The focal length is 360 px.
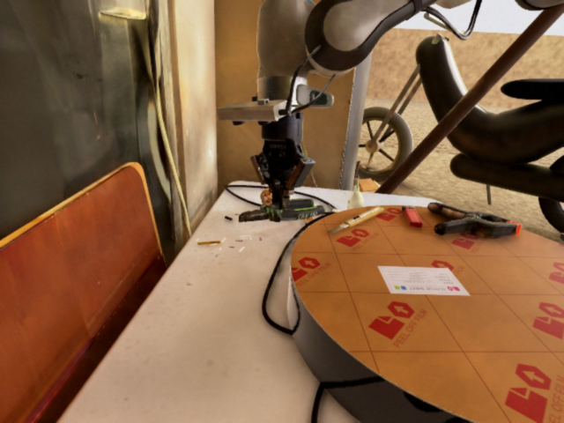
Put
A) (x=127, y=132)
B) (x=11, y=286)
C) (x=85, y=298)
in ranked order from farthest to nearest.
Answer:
(x=127, y=132) → (x=85, y=298) → (x=11, y=286)

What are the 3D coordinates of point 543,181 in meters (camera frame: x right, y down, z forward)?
(1.333, -0.155, 1.822)

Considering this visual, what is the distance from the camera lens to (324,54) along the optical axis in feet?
1.643

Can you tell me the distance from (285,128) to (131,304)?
39.4 cm

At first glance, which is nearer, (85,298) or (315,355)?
(315,355)

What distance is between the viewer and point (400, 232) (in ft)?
2.009

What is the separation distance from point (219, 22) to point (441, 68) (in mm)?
1494

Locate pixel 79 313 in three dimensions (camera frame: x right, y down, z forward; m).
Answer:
(-0.264, 0.133, 0.467)

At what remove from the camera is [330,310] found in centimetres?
41.5

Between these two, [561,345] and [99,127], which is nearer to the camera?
[561,345]

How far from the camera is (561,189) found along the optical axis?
1780mm

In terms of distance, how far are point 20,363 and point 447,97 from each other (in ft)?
6.979

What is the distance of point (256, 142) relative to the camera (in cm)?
103.8

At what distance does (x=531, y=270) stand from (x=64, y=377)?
2.114 ft

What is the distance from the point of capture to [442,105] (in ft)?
6.494

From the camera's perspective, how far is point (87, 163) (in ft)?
1.708

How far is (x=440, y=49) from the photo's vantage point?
76.82 inches
